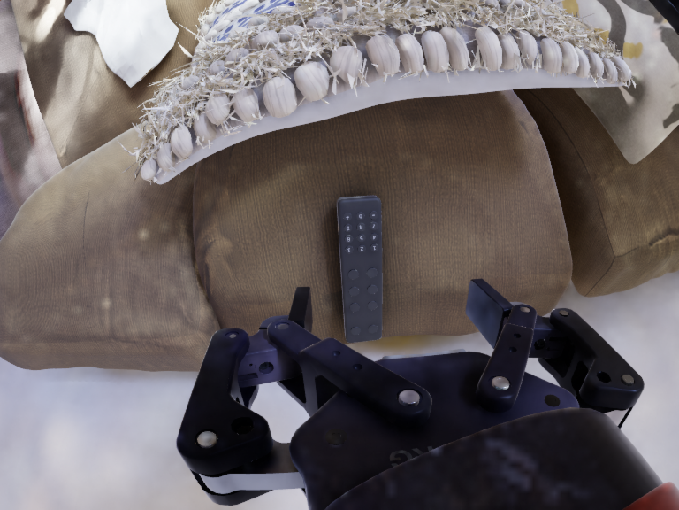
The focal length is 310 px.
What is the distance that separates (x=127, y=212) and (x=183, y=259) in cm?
11.4

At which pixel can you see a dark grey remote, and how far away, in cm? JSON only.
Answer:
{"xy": [355, 271], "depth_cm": 32.0}

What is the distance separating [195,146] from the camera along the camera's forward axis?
0.723ft

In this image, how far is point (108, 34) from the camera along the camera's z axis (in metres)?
0.38

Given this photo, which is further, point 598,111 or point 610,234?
point 610,234

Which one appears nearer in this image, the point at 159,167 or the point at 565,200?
the point at 159,167

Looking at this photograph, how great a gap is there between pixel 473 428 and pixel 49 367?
0.75 metres

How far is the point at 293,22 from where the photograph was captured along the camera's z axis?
185mm

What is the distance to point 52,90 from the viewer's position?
0.42 metres

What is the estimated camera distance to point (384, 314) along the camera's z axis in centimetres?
37.8

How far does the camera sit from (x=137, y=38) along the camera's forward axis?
1.263 ft

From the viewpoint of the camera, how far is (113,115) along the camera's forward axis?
1.644 ft

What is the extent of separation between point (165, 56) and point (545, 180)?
27.10 inches

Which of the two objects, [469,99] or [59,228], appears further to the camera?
[59,228]

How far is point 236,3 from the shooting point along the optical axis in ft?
1.08

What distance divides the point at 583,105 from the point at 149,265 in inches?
28.60

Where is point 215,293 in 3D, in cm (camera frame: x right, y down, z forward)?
(-15.1, 4.7, 35.0)

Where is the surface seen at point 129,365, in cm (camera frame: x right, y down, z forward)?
(-34.0, 17.8, 39.1)
